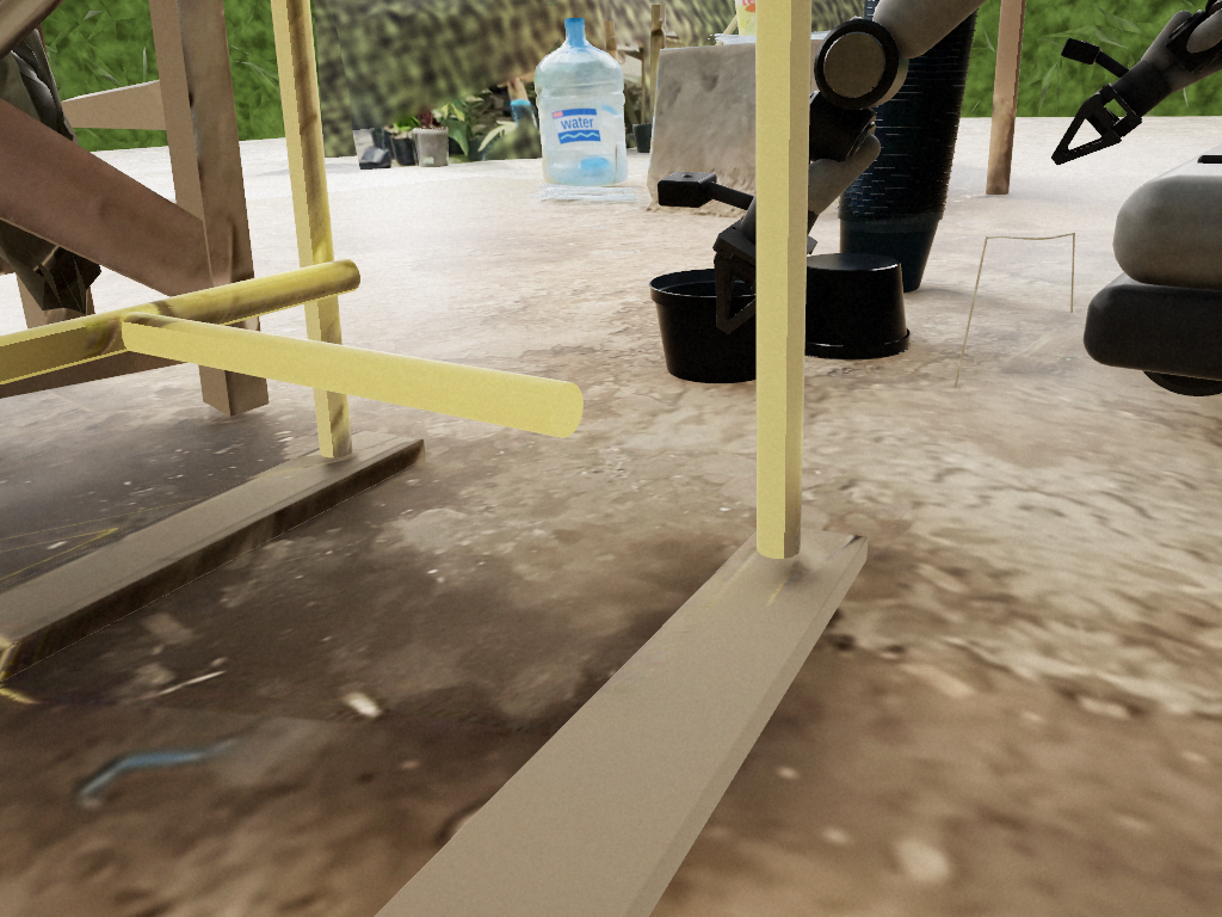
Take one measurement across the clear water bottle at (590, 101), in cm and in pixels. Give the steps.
Physical span ≈ 25.7 cm
Endpoints: (537, 105), (625, 100)
Apparent span = √((625 - 537)² + (105 - 100)²) = 88 px
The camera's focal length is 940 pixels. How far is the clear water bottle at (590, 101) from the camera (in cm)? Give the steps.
Depth = focal length · physical span / apparent span = 940 · 25.7 / 88 = 274.5 cm
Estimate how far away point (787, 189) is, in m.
0.47
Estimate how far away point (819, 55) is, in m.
0.73
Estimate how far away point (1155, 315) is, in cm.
74.8
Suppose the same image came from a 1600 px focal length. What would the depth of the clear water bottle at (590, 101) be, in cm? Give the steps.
Depth = focal length · physical span / apparent span = 1600 · 25.7 / 88 = 467.3 cm
